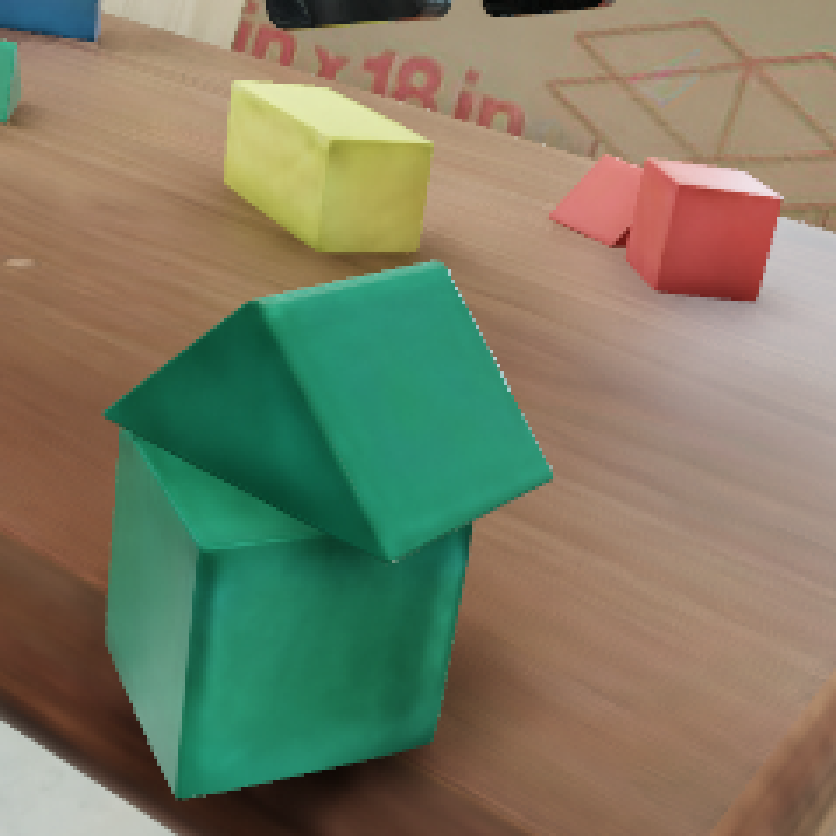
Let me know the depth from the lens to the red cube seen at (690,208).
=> 0.323 m
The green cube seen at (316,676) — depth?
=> 0.129 m
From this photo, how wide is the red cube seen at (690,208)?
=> 0.038 m
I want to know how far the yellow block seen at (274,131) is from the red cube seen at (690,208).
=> 0.107 m
